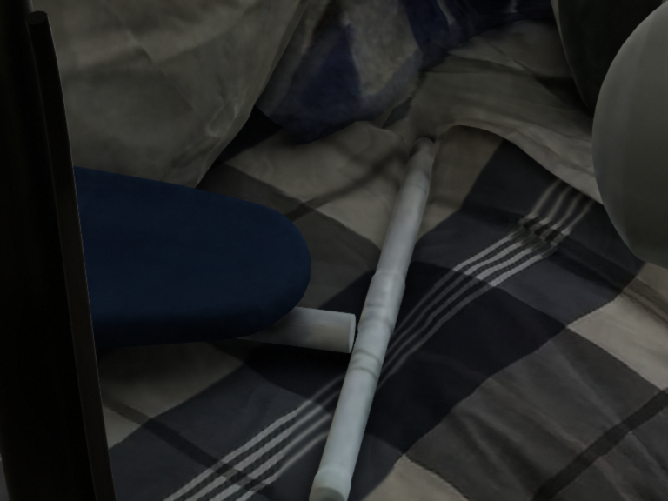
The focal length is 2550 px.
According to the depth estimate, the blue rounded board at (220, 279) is 1.53 meters from the camera.
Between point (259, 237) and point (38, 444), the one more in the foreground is point (38, 444).
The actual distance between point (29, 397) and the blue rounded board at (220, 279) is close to 0.78 meters.
